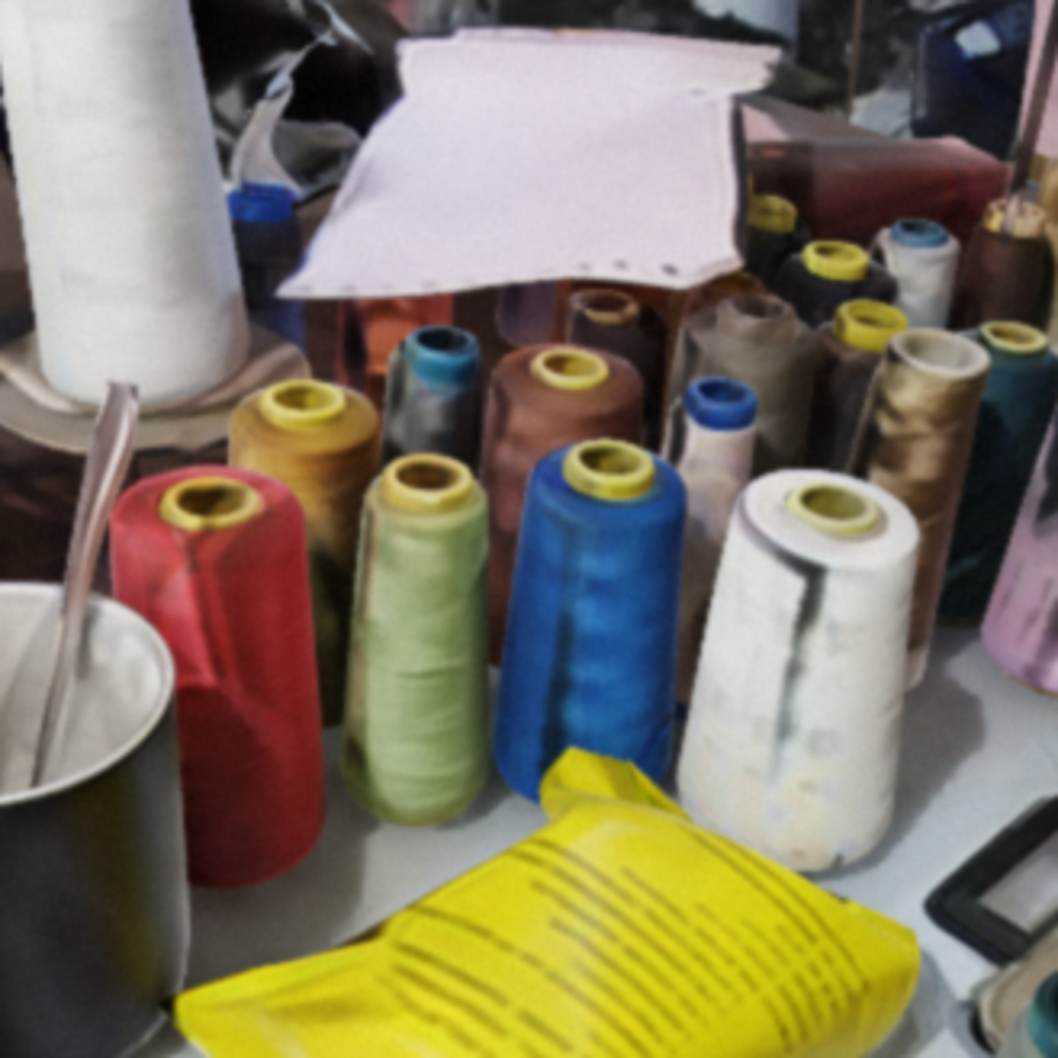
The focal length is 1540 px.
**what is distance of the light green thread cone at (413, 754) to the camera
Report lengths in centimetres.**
42.9 centimetres

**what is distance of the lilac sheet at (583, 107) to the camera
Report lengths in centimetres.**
56.6 centimetres

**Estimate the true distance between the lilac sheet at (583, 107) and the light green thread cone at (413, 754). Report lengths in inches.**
10.5 inches

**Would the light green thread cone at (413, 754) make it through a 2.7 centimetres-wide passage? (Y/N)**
N

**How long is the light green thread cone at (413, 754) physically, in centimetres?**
10.7 centimetres

